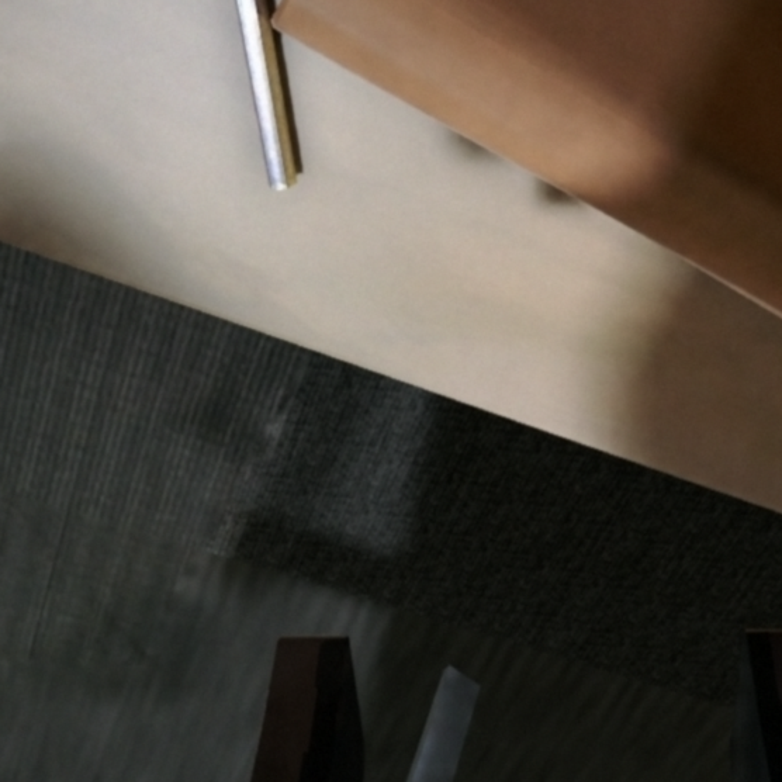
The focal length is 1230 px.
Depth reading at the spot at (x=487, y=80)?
around 12.1 centimetres
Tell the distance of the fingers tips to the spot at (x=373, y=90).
around 9.9 centimetres
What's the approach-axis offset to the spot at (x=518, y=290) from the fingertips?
around 9.0 centimetres
